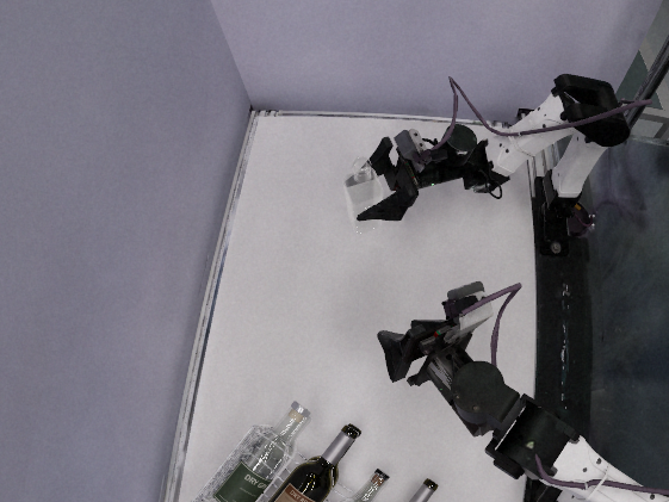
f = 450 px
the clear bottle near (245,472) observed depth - 65.8 cm
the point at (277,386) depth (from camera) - 88.9 cm
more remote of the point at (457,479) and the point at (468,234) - the point at (468,234)
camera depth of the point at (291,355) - 91.1 cm
